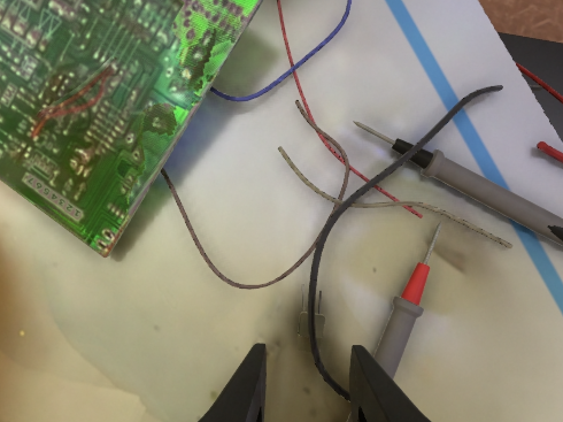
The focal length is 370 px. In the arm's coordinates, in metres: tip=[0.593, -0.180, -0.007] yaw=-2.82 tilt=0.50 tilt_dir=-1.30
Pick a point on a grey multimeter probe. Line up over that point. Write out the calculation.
Grey multimeter probe: pixel (391, 346)
Spot straight below the gripper: (298, 316)
Error right in the image ≈ 0.039 m
Error up in the image ≈ -0.009 m
Image right, in the arm's axes = (cos(yaw), sin(yaw)) = (cos(-2.82), sin(-2.82)) = (-0.949, -0.316)
Image up, in the arm's axes = (-sin(yaw), cos(yaw)) = (0.316, -0.949)
Move = error right · image right + error up · image up = 0.039 · (-0.949, -0.316) + (-0.009) · (0.316, -0.949) = (-0.040, -0.004) m
Target = tip + move = (0.593, -0.180) + (-0.040, -0.004) = (0.553, -0.184) m
Distance to move = √((-0.040)² + (-0.004)²) = 0.040 m
Lined up before the move (within 0.02 m)? 0.040 ≥ 0.02, so no
